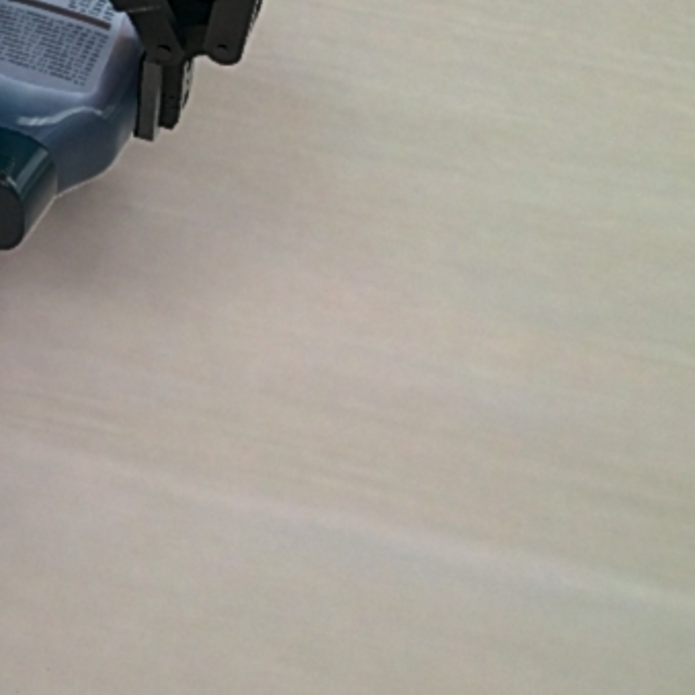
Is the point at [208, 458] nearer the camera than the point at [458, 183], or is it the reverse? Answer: point at [208, 458]
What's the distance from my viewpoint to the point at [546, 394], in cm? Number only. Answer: 56.8
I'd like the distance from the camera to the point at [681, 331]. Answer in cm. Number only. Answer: 59.2
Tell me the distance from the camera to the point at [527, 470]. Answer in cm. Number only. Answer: 54.9
